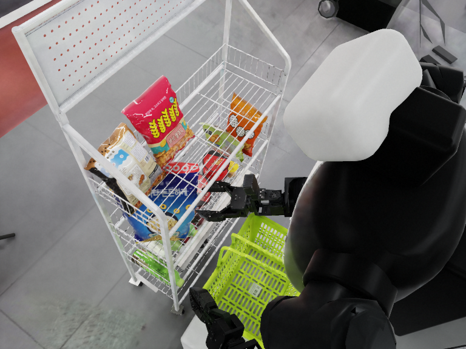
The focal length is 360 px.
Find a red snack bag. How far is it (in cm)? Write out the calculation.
Position in the image: (167, 132)
Edges: (142, 136), (180, 109)
Size in pixels = √((180 - 142)² + (136 - 109)²) = 47 px
True size ≈ 14.2 cm
Distance = focal length × true size / size in pixels = 360 × 14.2 / 47 = 108.8 cm
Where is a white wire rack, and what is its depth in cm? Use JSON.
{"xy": [58, 101], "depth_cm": 71.1}
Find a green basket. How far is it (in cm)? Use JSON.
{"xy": [251, 222], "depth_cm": 117.3}
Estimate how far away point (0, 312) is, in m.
1.638
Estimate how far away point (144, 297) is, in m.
1.740
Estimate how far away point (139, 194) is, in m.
0.809
